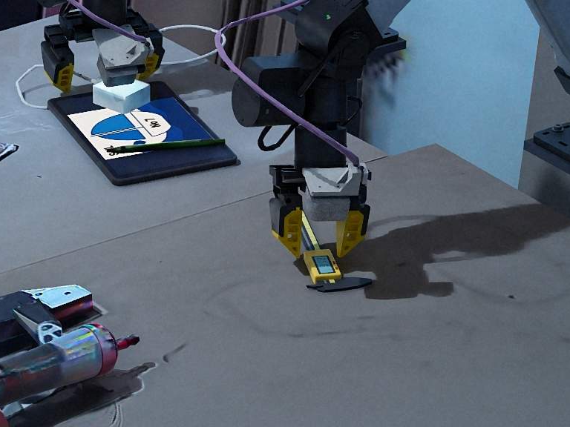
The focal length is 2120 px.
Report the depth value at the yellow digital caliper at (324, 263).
about 2.34 metres
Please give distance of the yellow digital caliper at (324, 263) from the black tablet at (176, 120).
about 0.41 metres
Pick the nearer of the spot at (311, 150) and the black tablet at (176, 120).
the spot at (311, 150)
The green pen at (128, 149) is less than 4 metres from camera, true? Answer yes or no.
yes
